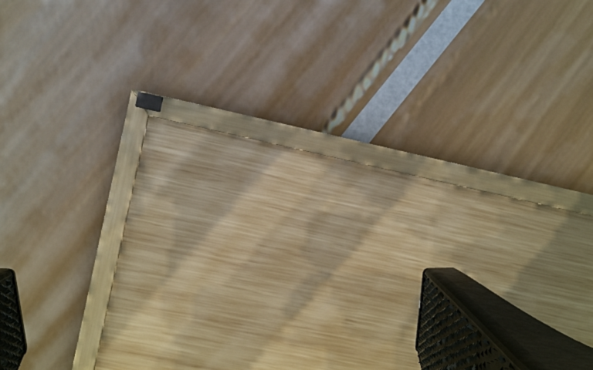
**What is the depth value of pixel 398,179?**
about 0.241 meters

**Estimate depth: pixel 112,14.**
about 0.251 meters

**how far away is pixel 305,270 from the camera in this shot**
about 0.238 meters

**If I'm looking through this camera, how far away is pixel 391,3?**
about 0.262 meters

**What's the as-the-crow-flies distance from pixel 398,179 to pixel 70,277?**
about 0.150 meters

**If I'm looking through this camera, how far away is pixel 70,277?**
about 0.252 meters

**Please compute the straight-line distance between pixel 112,14 and pixel 305,270.**
about 0.141 meters

**What depth would a depth sensor at the camera report for pixel 340,17?**
about 0.260 meters

